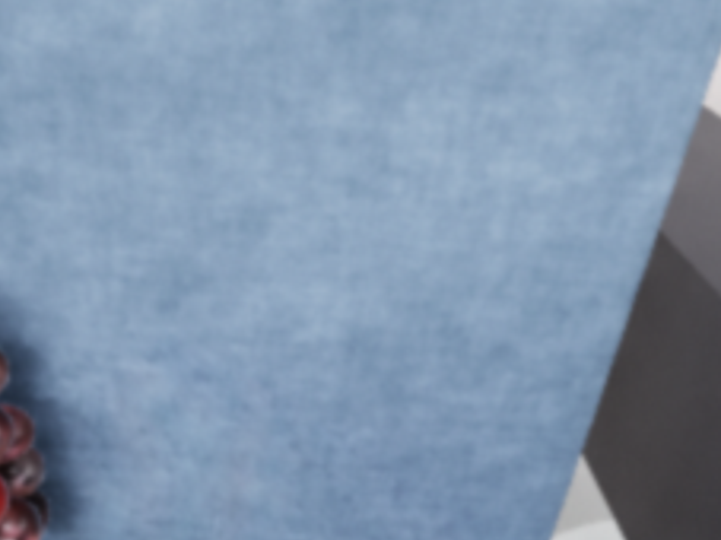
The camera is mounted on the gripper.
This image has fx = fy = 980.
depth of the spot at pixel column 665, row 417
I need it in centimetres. 48.3
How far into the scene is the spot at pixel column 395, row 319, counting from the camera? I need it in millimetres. 294
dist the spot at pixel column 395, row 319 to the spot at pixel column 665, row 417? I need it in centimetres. 23.8
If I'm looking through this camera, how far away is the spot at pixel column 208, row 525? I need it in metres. 0.320
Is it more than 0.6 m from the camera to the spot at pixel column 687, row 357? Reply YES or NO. NO
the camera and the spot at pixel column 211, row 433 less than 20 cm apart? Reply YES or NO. NO
